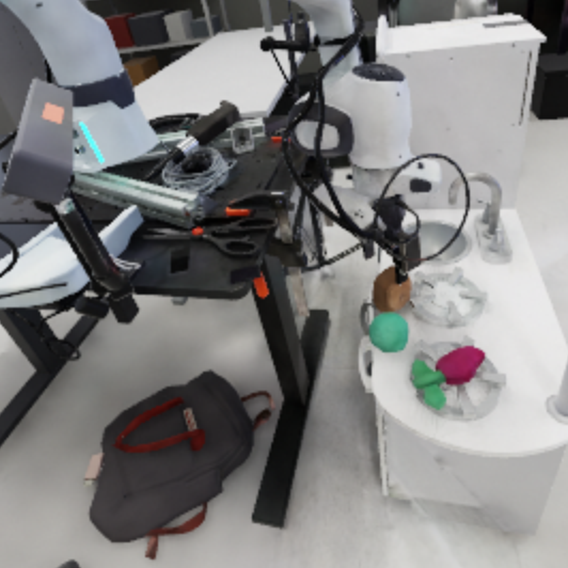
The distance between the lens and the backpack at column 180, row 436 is 110 cm.
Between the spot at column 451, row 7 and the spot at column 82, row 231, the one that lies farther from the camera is the spot at column 451, row 7.
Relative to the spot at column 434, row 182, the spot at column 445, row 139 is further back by 31 cm.
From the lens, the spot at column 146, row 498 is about 105 cm away.
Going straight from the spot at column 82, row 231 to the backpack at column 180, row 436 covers 81 cm.
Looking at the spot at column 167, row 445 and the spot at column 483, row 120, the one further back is the spot at column 167, row 445.
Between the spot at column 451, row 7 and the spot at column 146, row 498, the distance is 206 cm.
